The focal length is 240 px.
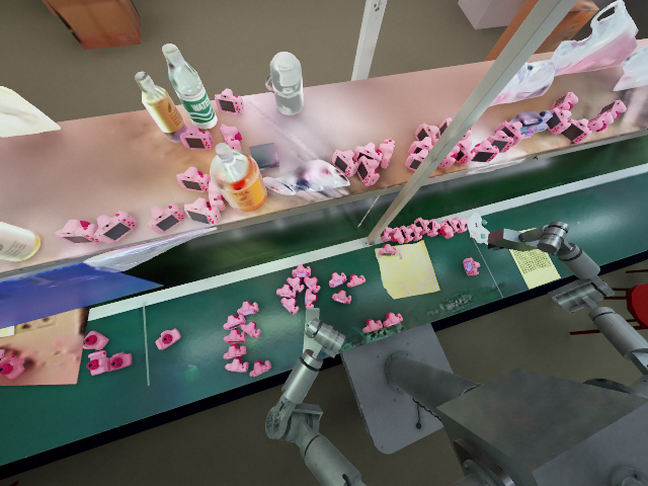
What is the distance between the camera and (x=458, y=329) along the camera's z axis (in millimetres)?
1787

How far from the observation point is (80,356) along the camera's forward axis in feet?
2.929

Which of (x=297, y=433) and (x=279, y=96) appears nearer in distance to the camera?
(x=297, y=433)

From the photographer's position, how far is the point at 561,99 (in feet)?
2.751

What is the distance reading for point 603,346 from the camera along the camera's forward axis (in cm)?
183.6

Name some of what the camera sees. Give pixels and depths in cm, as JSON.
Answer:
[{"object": "white bag", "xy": [616, 33], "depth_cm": 76.5}, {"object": "crumpled film", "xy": [302, 181], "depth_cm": 66.1}, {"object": "yellow sheet", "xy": [397, 268], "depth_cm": 109.9}, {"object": "grey post", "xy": [482, 98], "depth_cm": 40.4}]

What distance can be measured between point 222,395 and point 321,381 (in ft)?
2.124

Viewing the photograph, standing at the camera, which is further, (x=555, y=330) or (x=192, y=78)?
(x=555, y=330)

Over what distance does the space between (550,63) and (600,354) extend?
7.453ft

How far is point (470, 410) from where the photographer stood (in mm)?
588

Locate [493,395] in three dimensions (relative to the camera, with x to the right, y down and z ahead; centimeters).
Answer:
(43.9, 39.4, 61.4)

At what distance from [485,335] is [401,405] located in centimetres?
100.3

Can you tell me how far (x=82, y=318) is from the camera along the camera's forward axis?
36.71 inches

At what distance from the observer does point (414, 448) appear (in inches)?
60.44

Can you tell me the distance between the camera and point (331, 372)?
1631mm

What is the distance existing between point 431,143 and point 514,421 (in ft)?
2.350

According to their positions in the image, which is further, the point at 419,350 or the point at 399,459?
the point at 399,459

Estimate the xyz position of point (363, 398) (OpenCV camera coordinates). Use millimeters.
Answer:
(206, 801, 1223)
